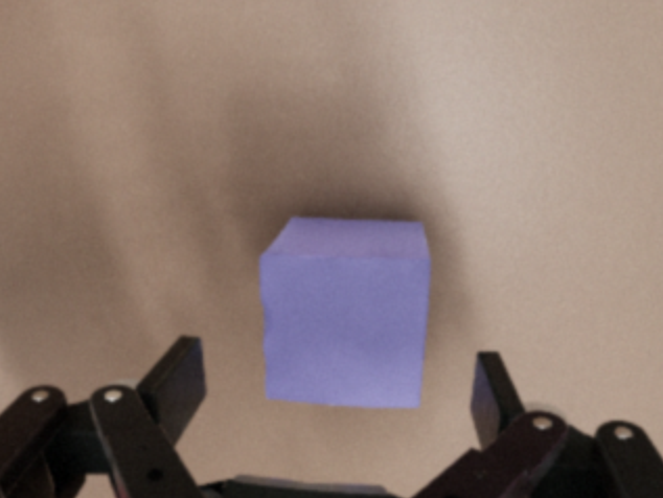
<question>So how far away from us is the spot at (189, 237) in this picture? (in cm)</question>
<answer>24.1</answer>
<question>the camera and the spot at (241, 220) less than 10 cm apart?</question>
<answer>no</answer>
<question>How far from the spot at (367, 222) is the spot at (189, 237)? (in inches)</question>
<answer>3.4</answer>
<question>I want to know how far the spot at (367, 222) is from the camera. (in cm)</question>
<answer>22.3</answer>
